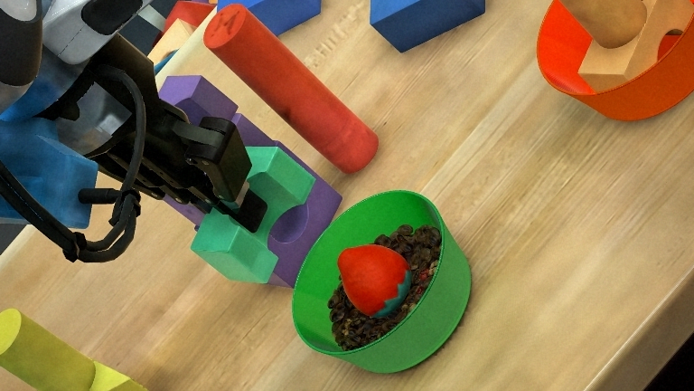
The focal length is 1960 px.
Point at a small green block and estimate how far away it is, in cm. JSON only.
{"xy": [257, 266], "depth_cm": 119.4}
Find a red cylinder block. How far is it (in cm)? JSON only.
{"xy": [274, 70], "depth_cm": 131.5}
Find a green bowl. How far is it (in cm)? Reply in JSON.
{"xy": [453, 300], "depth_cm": 122.5}
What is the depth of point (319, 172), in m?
1.41
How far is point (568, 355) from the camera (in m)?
1.17
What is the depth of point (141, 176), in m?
1.18
